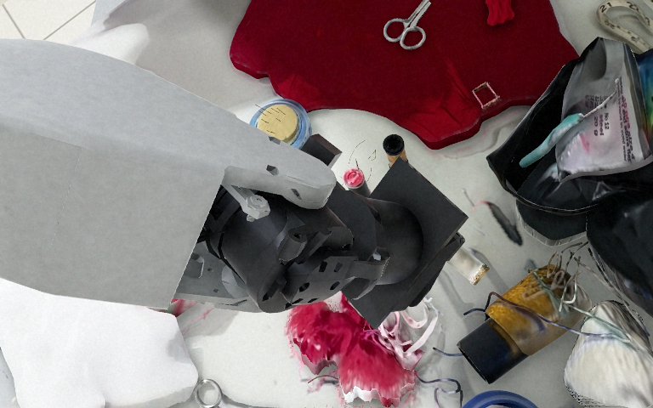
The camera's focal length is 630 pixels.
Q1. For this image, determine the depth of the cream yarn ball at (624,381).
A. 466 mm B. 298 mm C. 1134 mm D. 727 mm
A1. A.

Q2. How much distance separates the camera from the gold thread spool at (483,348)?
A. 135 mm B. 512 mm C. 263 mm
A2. B.

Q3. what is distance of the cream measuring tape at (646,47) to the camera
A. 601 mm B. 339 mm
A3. A.

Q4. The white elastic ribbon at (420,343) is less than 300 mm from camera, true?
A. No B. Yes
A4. A.

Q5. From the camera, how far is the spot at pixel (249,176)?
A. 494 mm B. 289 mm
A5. B.

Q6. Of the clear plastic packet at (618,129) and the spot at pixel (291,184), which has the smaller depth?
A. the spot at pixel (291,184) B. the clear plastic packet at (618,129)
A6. A.

